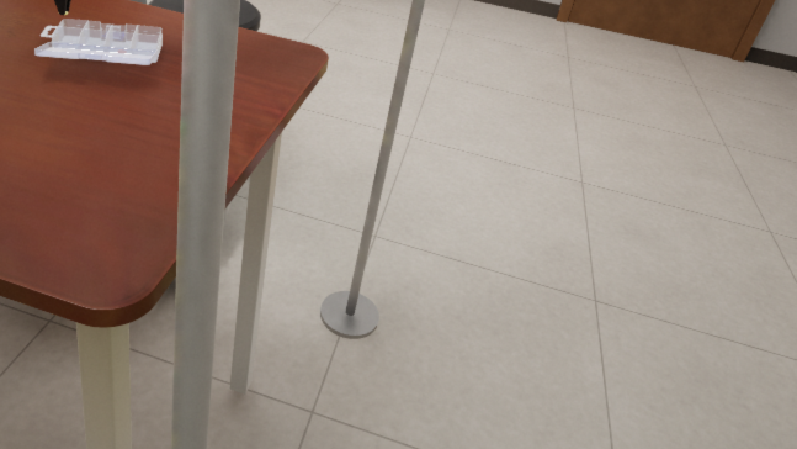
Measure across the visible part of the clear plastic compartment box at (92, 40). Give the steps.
True span ~ 15.7 cm
Edge pixels: (40, 36), (161, 46)
Span in the image = sqrt((161 - 40)**2 + (46 - 36)**2) = 121 px
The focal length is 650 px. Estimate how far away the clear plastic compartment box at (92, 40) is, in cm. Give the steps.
Depth = focal length * true span / span in the image = 650 * 15.7 / 121 = 84.3 cm
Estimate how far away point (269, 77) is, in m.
0.89
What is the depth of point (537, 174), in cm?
221.6
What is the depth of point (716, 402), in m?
1.47
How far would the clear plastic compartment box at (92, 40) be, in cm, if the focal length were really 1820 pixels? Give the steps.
Depth = focal length * true span / span in the image = 1820 * 15.7 / 121 = 236.1 cm
